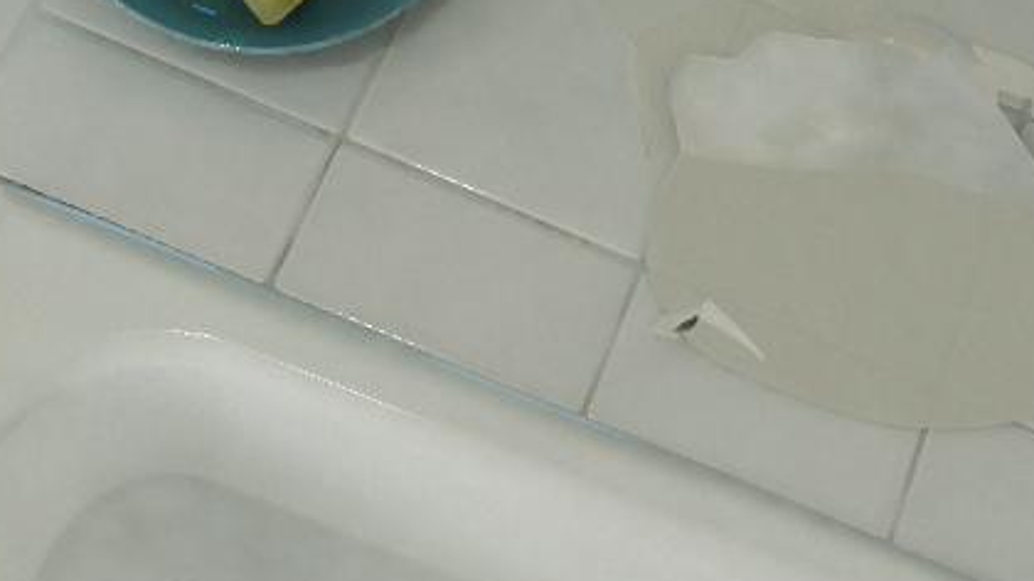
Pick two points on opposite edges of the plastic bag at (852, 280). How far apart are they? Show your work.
True size ≈ 12.9 cm
Opposite edges: (839, 410), (877, 44)
Apparent size = √((877 - 839)² + (410 - 44)²) = 368 px
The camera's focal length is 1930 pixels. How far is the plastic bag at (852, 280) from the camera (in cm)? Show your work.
Depth = focal length × true size / apparent size = 1930 × 12.9 / 368 = 67.7 cm
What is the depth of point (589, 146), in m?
0.675
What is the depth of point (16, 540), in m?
0.678
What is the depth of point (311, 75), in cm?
66.3
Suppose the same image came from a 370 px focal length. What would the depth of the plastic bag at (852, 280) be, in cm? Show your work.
Depth = focal length × true size / apparent size = 370 × 12.9 / 368 = 13.0 cm
